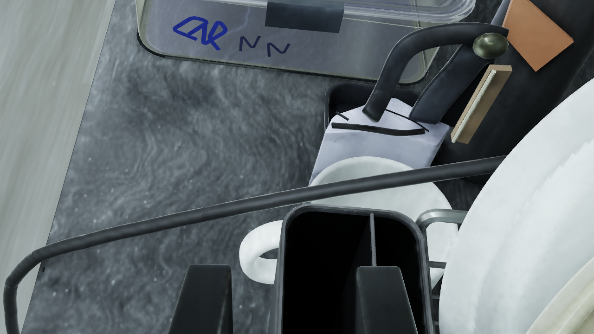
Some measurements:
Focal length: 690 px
- What is the depth value of the point at [548, 5] in cm?
- Around 39.1 centimeters.
- Where along the depth axis is the point at [234, 109], counting from the camera in cm?
- Around 51.7 centimeters.
- how far away is the point at [216, 221] from the camera in this shot
(in cm)
- Around 45.4 centimeters.
